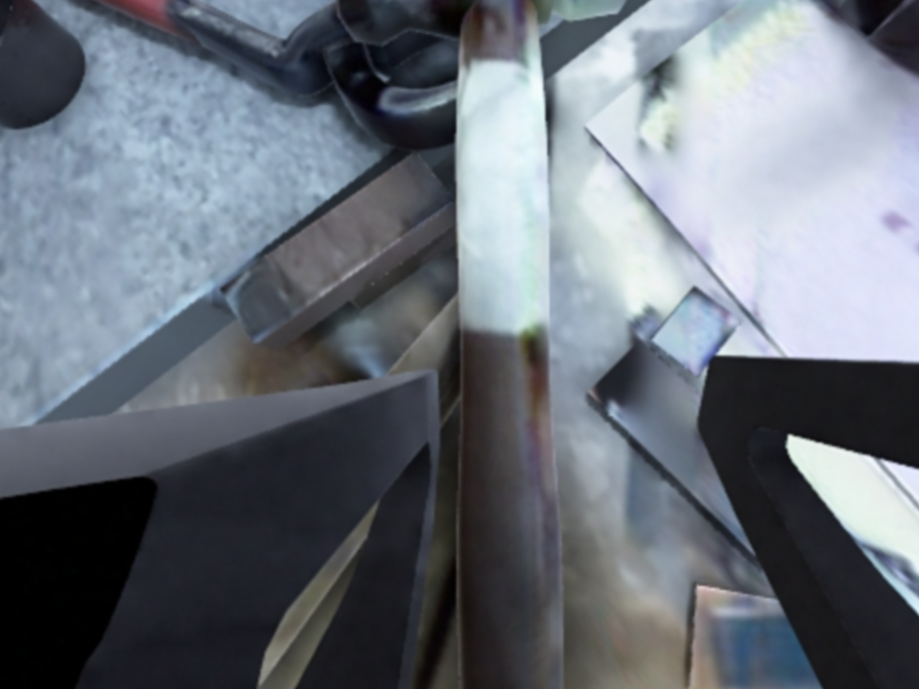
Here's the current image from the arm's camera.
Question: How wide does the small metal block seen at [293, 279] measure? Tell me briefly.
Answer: About 33 mm across.

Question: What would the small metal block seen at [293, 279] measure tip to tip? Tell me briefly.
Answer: around 73 mm

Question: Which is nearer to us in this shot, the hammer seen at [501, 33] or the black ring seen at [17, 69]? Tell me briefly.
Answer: The nearer one is the hammer.

